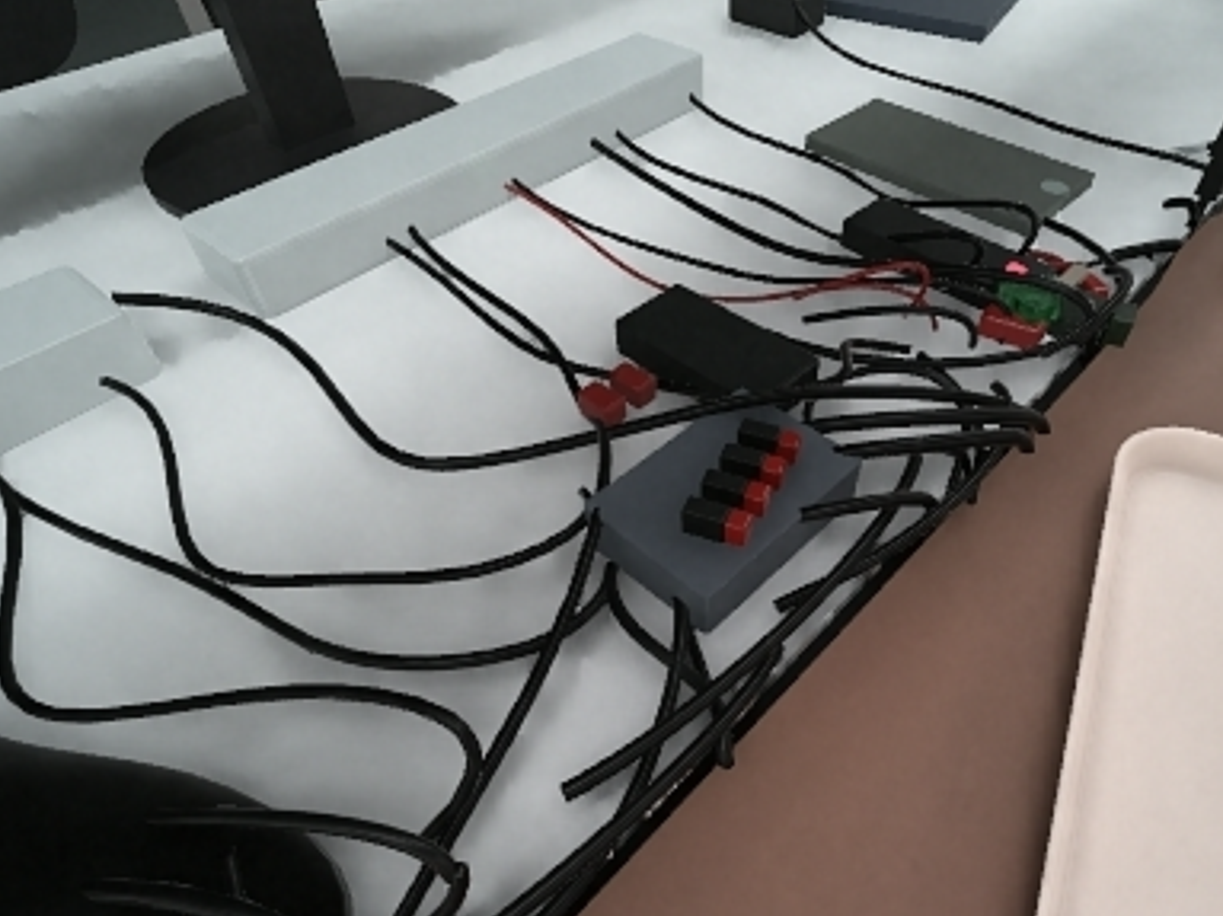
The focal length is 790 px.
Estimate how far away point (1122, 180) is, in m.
0.486
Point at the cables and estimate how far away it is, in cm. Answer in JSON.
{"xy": [509, 655], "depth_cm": 25.4}
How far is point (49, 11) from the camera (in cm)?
103.7
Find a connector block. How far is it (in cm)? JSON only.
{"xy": [723, 515], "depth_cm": 26.5}
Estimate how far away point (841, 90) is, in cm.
57.1
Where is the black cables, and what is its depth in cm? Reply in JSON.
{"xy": [608, 834], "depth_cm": 21.7}
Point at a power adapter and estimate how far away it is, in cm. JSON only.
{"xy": [665, 323], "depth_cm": 36.3}
